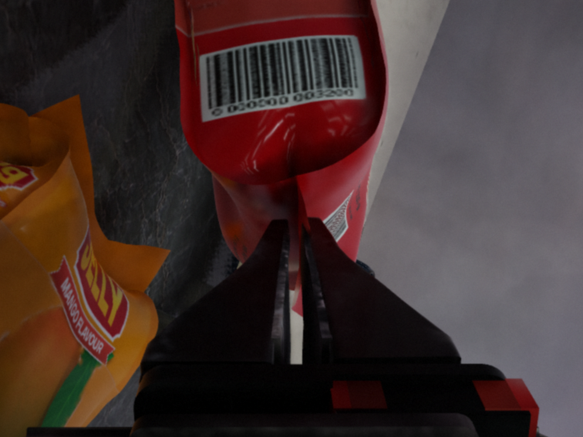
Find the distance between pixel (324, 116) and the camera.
About 18.1 cm

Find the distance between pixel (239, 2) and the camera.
About 18.9 cm

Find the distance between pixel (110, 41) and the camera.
About 30.4 cm

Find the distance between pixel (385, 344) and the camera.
About 11.8 cm

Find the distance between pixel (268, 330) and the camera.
About 12.4 cm

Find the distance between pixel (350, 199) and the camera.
About 23.0 cm

